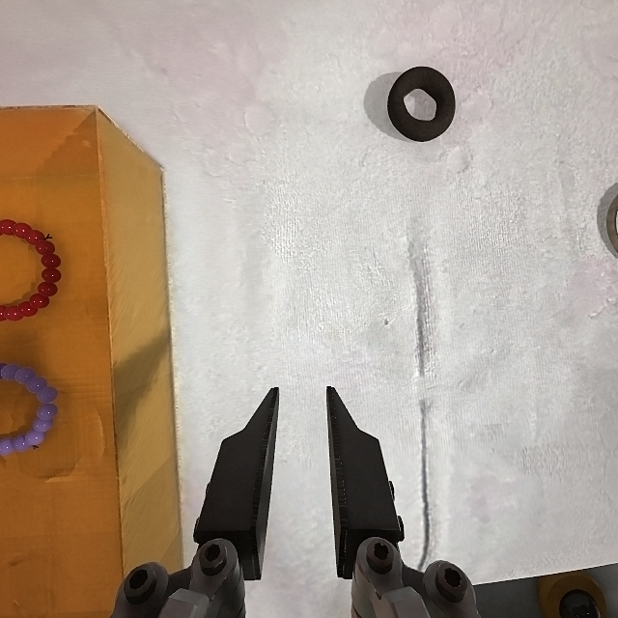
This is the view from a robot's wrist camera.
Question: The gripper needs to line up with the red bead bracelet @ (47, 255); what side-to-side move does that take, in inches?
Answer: Approximately 6in to the left.

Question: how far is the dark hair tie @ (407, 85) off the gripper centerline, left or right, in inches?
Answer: 3in to the right to line up with the dark hair tie @ (407, 85).

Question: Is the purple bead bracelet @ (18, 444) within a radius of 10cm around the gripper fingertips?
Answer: no

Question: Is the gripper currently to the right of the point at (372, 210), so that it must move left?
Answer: no

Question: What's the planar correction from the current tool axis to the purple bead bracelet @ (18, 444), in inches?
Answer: In the gripper's own frame, pointing the fingers straight at the purple bead bracelet @ (18, 444) calls for a shift of 7in to the left and 3in down.

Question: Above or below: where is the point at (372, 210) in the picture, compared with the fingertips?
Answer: The point at (372, 210) appears above the fingertips in the picture.

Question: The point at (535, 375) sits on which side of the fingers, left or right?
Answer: Confirmed: right.

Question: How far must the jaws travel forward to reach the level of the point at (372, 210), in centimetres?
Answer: Roughly 13cm ahead of the tips.

